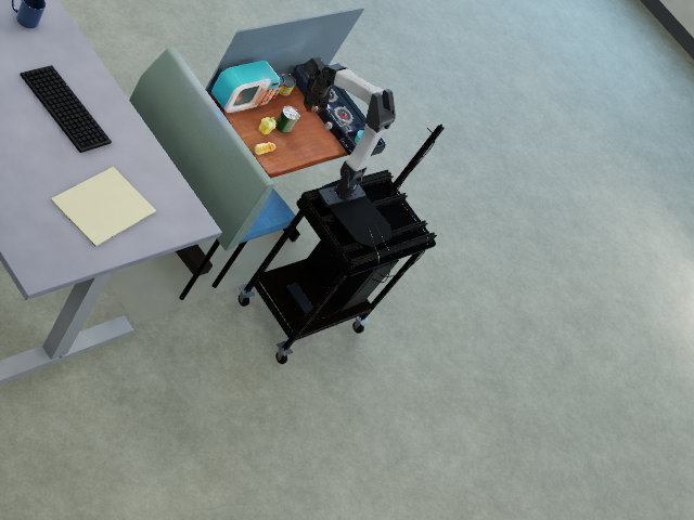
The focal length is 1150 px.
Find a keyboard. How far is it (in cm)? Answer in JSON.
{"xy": [89, 135], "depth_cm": 380.1}
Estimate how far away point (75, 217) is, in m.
3.59
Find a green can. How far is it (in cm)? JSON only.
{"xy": [292, 113], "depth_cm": 431.7}
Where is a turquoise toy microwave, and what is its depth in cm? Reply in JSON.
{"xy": [261, 80], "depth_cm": 422.3}
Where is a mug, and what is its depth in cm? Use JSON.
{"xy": [33, 9], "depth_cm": 392.4}
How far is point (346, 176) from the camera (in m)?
4.17
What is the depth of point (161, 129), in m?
4.29
